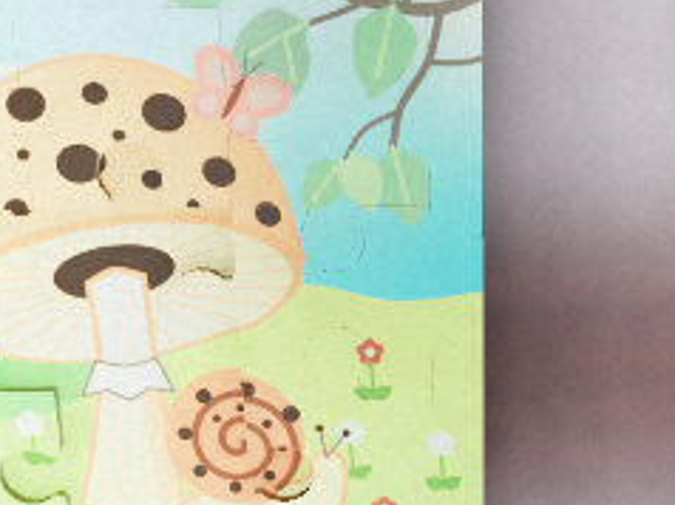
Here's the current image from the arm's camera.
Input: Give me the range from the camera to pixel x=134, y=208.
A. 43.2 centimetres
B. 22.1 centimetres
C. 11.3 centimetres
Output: B
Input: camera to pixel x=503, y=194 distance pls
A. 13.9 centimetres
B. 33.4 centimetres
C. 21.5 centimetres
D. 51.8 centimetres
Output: C
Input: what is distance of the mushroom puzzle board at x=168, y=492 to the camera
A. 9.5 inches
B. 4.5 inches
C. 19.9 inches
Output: A
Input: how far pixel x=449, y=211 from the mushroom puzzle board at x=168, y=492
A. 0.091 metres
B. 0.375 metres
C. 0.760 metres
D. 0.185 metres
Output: A
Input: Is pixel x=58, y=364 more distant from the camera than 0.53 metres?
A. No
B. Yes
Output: A
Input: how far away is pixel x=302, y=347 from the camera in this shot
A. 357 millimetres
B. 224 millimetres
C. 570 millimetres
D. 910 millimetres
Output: B
